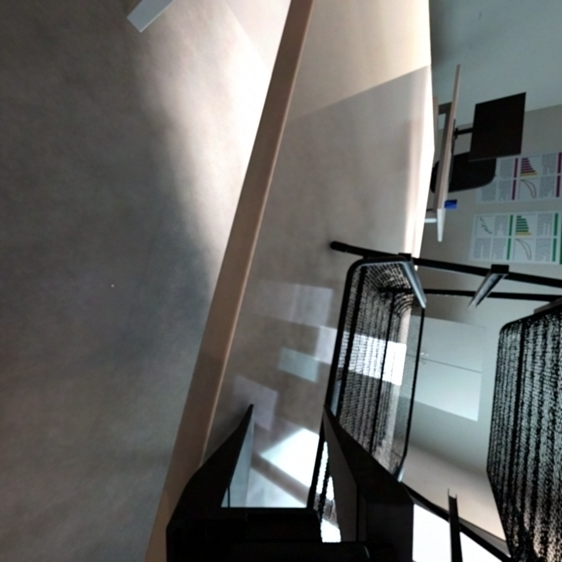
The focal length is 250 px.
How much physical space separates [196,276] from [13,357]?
0.551 meters

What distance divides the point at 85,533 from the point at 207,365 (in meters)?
1.099

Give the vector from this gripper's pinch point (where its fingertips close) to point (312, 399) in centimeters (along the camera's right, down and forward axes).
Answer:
(3.0, 3.7, 9.5)

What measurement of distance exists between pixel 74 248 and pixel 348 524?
2.764ft

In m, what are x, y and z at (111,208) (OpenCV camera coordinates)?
(-0.507, -0.216, 0.740)

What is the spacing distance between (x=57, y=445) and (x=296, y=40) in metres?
1.036

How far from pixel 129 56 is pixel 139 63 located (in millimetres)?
27

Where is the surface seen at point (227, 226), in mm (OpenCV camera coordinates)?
(-243, -248, 1121)

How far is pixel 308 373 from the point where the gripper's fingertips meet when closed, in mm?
84

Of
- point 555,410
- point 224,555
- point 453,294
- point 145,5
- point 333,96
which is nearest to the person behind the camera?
point 224,555

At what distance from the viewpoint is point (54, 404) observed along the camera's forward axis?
2.211 ft

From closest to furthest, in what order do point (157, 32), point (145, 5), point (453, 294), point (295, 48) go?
1. point (295, 48)
2. point (453, 294)
3. point (145, 5)
4. point (157, 32)

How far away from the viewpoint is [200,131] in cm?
96.0

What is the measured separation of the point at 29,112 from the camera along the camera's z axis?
0.583 meters

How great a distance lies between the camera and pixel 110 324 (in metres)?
0.768

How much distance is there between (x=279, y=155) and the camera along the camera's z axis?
7.22 inches

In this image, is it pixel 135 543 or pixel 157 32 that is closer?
pixel 157 32

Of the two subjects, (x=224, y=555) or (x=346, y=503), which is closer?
(x=224, y=555)

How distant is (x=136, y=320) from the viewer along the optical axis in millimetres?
833

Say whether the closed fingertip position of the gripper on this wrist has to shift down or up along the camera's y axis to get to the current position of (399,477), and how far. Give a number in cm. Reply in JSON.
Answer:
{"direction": "down", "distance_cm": 18.8}

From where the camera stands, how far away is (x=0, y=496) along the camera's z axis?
1.991 feet

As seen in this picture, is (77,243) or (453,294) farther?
(77,243)

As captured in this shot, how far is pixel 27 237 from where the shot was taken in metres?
0.600

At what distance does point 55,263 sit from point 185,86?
74.1cm

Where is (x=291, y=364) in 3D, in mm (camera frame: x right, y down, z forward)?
(10, 77, 230)

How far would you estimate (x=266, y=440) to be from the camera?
207mm

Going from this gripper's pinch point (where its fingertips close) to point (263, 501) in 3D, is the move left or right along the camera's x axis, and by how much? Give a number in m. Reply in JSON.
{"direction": "left", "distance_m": 0.021}
